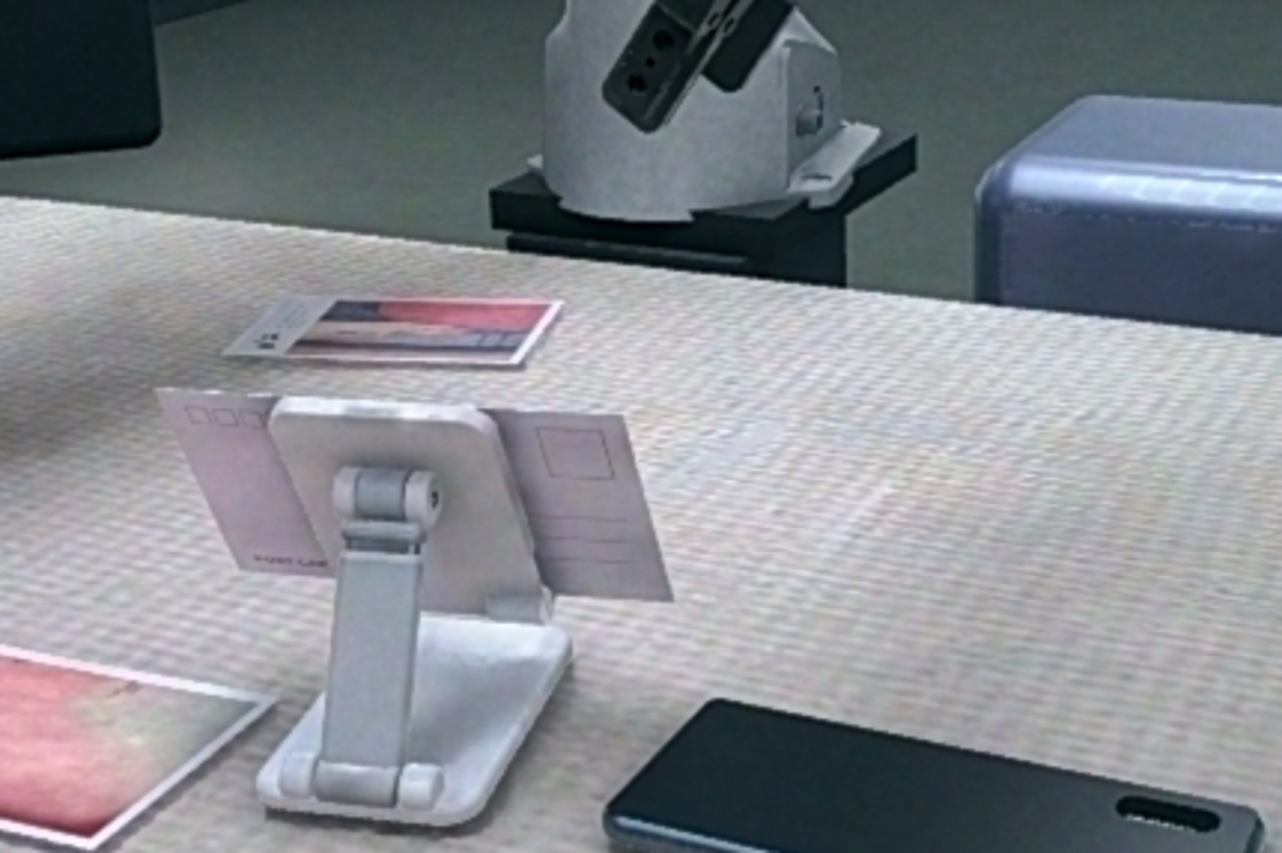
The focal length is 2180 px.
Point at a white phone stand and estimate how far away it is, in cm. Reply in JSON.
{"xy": [430, 484], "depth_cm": 60.4}
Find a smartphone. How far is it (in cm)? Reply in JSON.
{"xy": [708, 791], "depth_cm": 58.7}
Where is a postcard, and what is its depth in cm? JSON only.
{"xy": [582, 454], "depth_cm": 60.4}
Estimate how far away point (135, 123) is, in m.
2.14
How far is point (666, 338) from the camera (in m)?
1.00
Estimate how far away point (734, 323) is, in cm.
101.3
